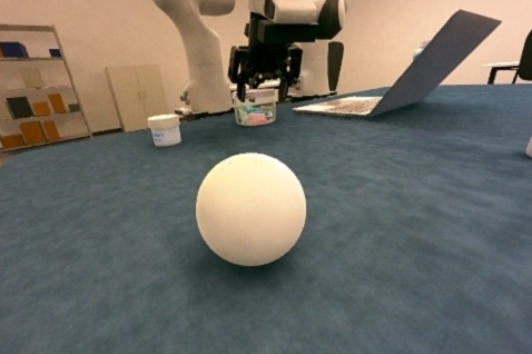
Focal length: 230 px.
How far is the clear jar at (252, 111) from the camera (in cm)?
53.3
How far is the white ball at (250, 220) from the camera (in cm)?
11.8
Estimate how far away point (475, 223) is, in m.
0.16
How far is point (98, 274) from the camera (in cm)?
14.4
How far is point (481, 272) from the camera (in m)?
0.12
